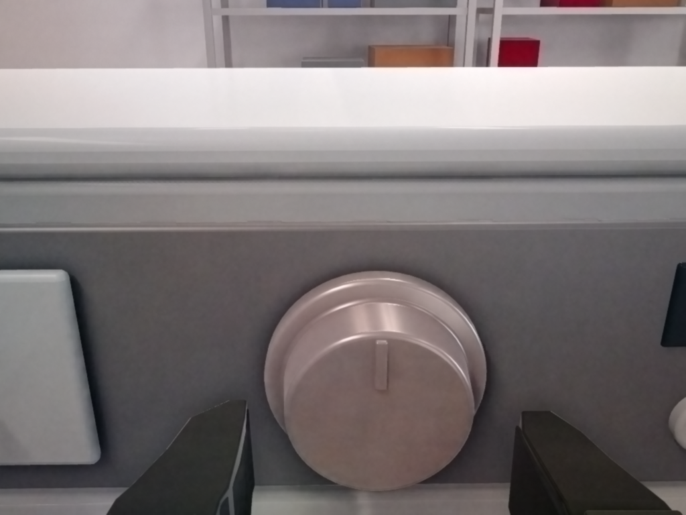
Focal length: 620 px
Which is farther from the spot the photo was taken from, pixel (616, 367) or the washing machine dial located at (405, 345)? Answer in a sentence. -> Measured from the camera, the farther of pixel (616, 367) and the washing machine dial located at (405, 345) is pixel (616, 367).
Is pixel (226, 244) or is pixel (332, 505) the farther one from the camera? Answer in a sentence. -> Out of pixel (226, 244) and pixel (332, 505), the one further from the camera is pixel (332, 505).
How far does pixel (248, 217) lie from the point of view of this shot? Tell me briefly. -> The distance between the lens and pixel (248, 217) is 13.2 cm.
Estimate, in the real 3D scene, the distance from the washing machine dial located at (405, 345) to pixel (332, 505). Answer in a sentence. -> The estimated distance from pixel (332, 505) to the washing machine dial located at (405, 345) is 6.2 cm.
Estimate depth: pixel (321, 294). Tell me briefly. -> Looking through the camera, pixel (321, 294) is about 13.0 cm away.
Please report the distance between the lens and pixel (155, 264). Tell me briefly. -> The picture puts pixel (155, 264) at a depth of 13.3 cm.
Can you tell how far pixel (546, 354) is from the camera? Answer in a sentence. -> Relative to the camera, pixel (546, 354) sits at a depth of 14.2 cm.
